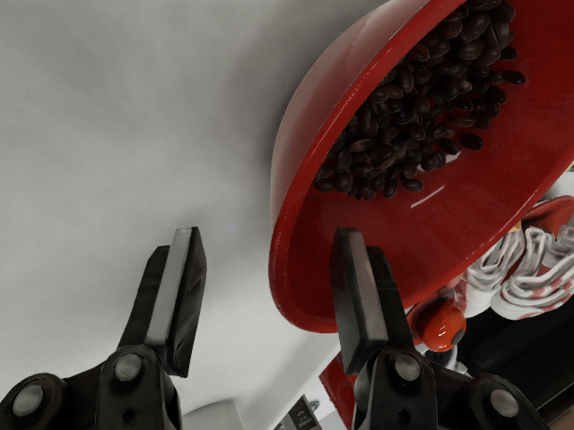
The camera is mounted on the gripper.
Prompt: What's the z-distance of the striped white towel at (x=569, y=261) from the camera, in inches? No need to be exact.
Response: Around 13 in

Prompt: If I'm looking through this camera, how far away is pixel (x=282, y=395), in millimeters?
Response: Around 338 mm

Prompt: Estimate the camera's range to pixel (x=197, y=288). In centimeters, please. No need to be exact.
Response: Around 10 cm

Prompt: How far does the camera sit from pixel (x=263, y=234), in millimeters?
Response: Around 182 mm

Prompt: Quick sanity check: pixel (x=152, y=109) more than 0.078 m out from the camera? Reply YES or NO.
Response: YES

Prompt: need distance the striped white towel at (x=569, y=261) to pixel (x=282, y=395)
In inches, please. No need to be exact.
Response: Around 12 in

